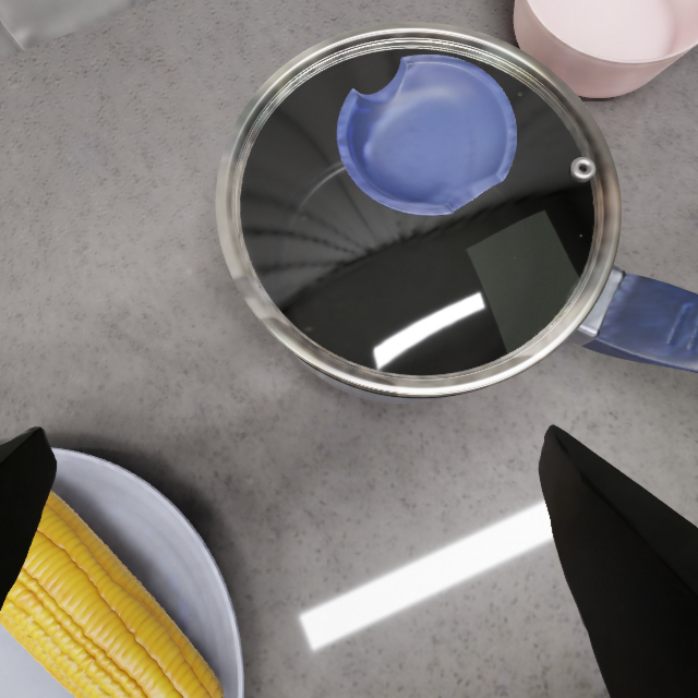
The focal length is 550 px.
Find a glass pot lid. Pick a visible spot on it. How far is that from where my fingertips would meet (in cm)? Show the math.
Where the fingertips would meet: pixel (299, 453), depth ≈ 9.7 cm
Glass pot lid: pixel (432, 164), depth ≈ 19.6 cm
Ahead = object depth − fingertip depth = 19.6 − 9.7 = 9.9 cm
Right of the fingertips ≈ 3.9 cm
Down from the fingertips ≈ -8.5 cm
Straight-line distance = √(ahead² + right² + down²) = √(9.9² + 3.9² + (-8.5)²) = 13.6 cm
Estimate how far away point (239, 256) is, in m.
0.230
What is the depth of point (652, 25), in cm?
34.3
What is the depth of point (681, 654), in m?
0.061
